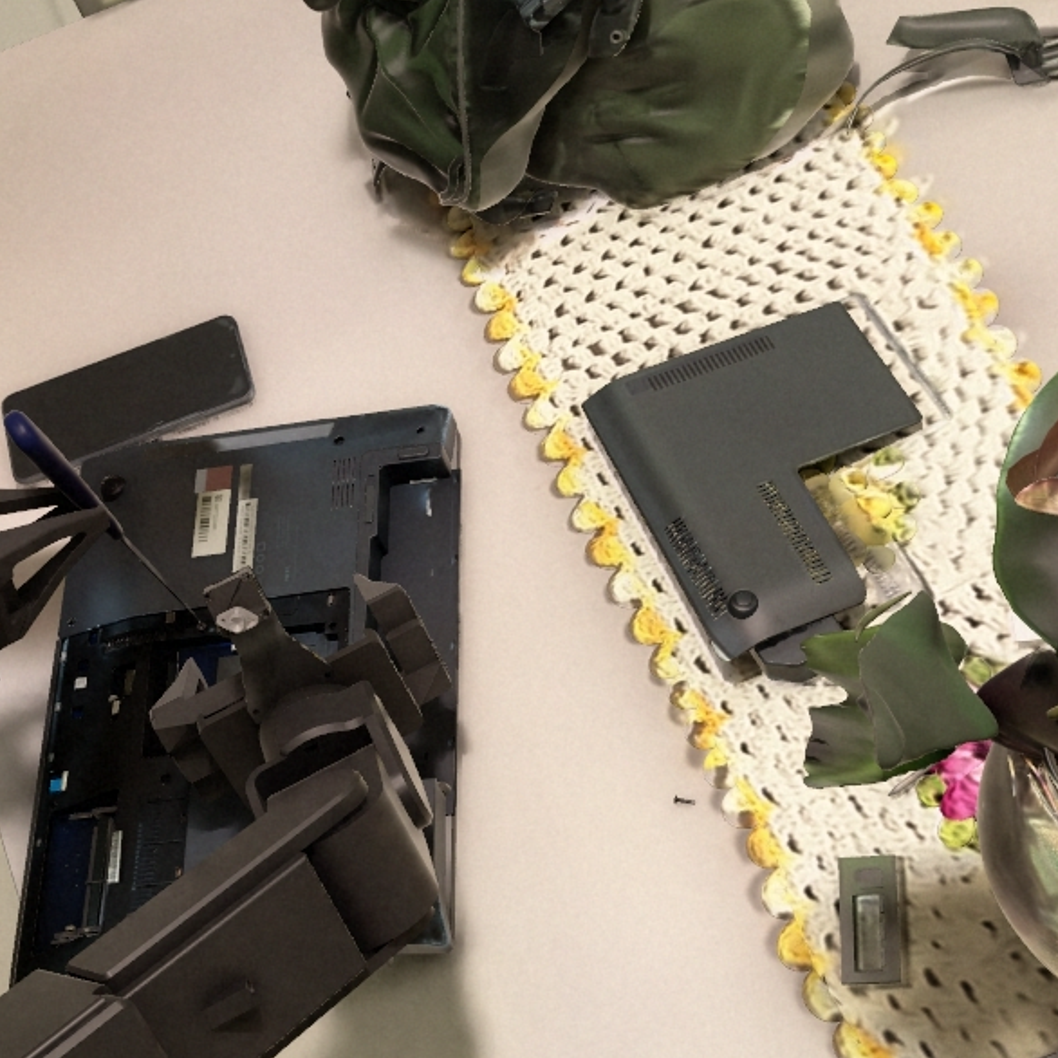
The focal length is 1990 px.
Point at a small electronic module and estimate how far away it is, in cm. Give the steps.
Pixel: (874, 923)
Endpoints: (866, 856), (871, 983)
Span in the image = sqrt((871 - 866)^2 + (983 - 856)^2) = 127 px
Actual span ≈ 6.8 cm
Distance = focal length * actual span / span in the image = 1990 * 6.8 / 127 = 106.6 cm
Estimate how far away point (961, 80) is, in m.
1.341
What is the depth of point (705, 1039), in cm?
101.4
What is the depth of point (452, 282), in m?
1.315
